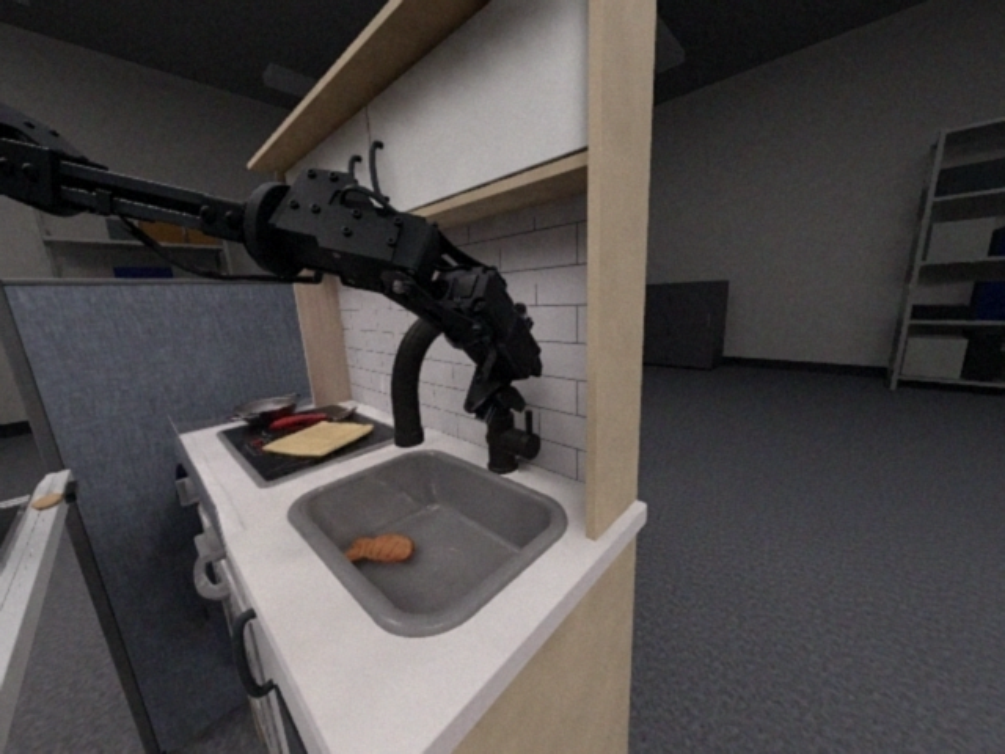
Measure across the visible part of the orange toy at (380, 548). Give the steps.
Real span ~ 6.8 cm
Edge pixels: (351, 548), (414, 548)
Span in the image = 414 - 351 = 63 px
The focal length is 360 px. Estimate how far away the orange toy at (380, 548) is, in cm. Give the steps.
Depth = focal length * real span / span in the image = 360 * 6.8 / 63 = 38.9 cm
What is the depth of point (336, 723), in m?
0.172
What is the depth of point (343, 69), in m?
0.355
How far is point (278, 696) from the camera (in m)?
0.309
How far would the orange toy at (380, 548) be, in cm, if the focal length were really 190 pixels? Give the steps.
Depth = focal length * real span / span in the image = 190 * 6.8 / 63 = 20.5 cm
